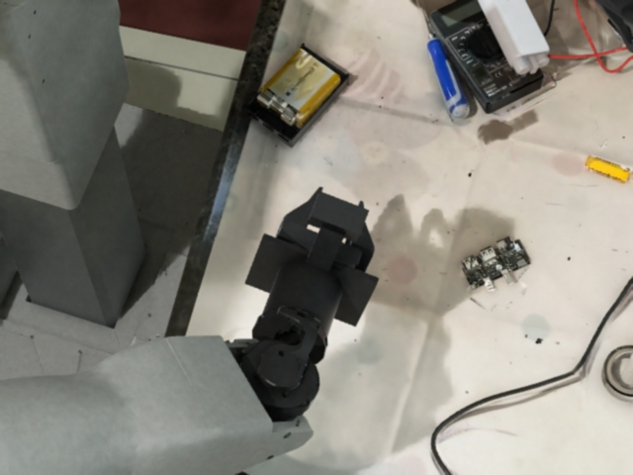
> Based on this photo, what's the distance between the small yellow block at pixel (618, 175) and the black cord at pixel (523, 389)? Reply in plain English.
Roughly 0.26 metres.
> Is the blue screwdriver at pixel (436, 51) nearer than 2.2 metres to the camera or not? Write 1 for yes and 0 for no.
1
> depth of the small yellow block at pixel (618, 175)
Reply in plain English.
Its depth is about 1.56 metres.
> Less than 4.8 metres between the lens and the spot at pixel (157, 154)? Write 1 for yes and 0 for no.
1
> Tell me if the tape roll at pixel (607, 375) is beyond 0.8 metres from the camera. Write 1 for yes and 0 for no.
1
> depth from camera for the yellow battery pack at pixel (311, 75)
Reply in plain English.
1.58 metres, roughly.
